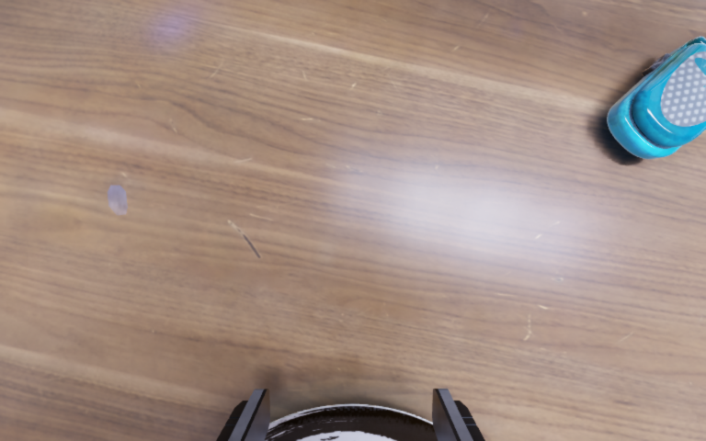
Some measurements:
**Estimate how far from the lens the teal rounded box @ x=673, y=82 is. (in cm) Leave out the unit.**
19.1

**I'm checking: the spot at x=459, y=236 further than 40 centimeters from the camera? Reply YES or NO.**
NO

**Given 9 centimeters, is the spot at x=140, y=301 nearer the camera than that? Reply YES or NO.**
NO

